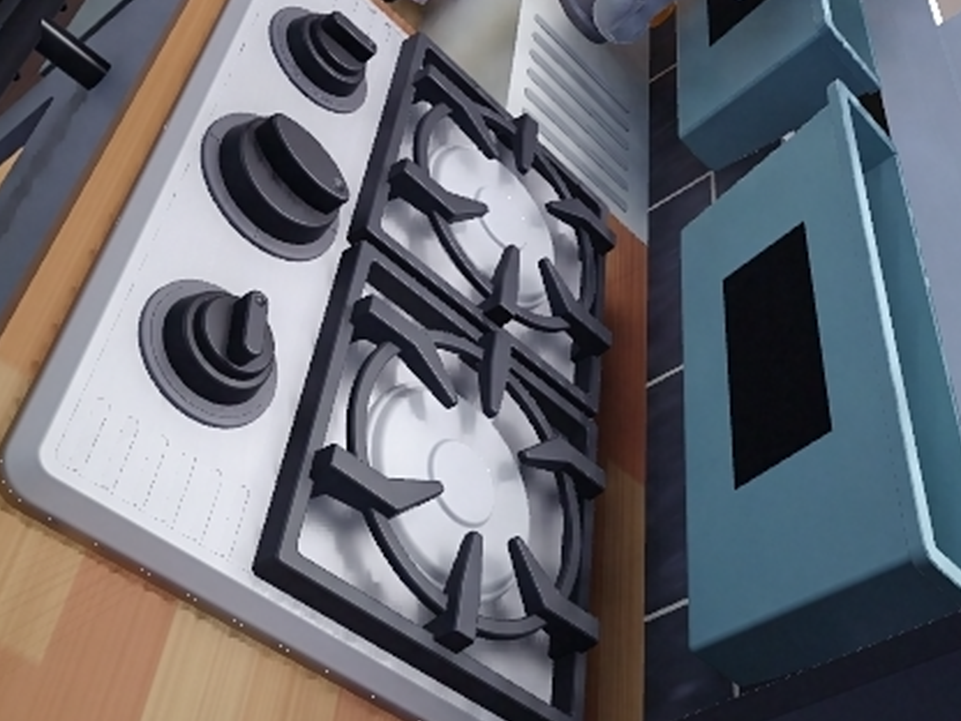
camera to the tap lever distance pls
Measure in cm. Just the number.
71.5
I'm about to grab the knob at 220,366. How wide is it, in cm? Just the number.
3.2
How far does the knob at 220,366 lie from the point of view of this shot, in cm? Just the number.
36.6
